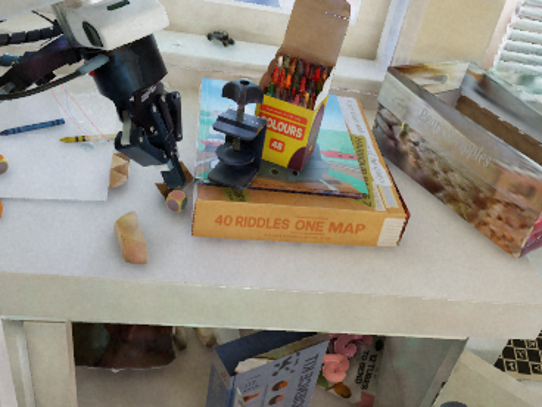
> Distance from camera to the picture book at pixel (335, 146): does it exceed 10 in?
yes
> How much farther off is the open rectangular container at pixel (452, 152) than the tan rounded block at pixel (131, 232)? Round it. Use a full sentence.
The open rectangular container at pixel (452, 152) sits deeper in the scene than the tan rounded block at pixel (131, 232), by 5 in.
> From the camera, how far is the black clamp at pixel (240, 154)? Round it. Use a full sentence.
The black clamp at pixel (240, 154) is at a depth of 26 in.
> How far away does the orange shallow box at pixel (233, 211) sit from the point where this was shot? Round it. Use a full sentence.
The depth at the orange shallow box at pixel (233, 211) is 26 in.
> How far does the camera sit from point (170, 168)? Round it. Use a full sentence.
From the viewpoint of this photo, point (170, 168) is 26 in away.
> Along the viewing direction, how far away is point (170, 140)? Round it. Use a full sentence.
The distance from the camera to point (170, 140) is 26 in.
> Pick the nearer of point (257, 295) and point (229, 384). Use a full sentence.
Out of point (257, 295) and point (229, 384), closest to the camera is point (257, 295).
> Camera-to-point (280, 220) range? Round it. Use a full sentence.
The estimated depth of point (280, 220) from the camera is 27 in.
